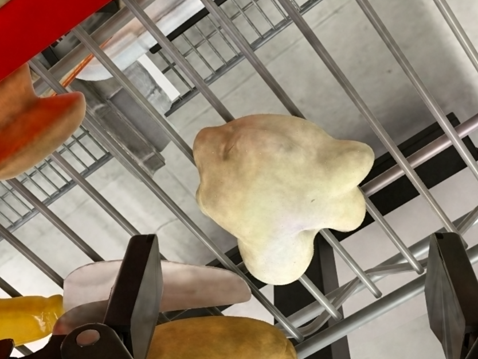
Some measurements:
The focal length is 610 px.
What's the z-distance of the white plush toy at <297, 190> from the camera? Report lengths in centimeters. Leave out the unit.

19.0

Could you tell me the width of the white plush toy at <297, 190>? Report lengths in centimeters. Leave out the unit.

4.8

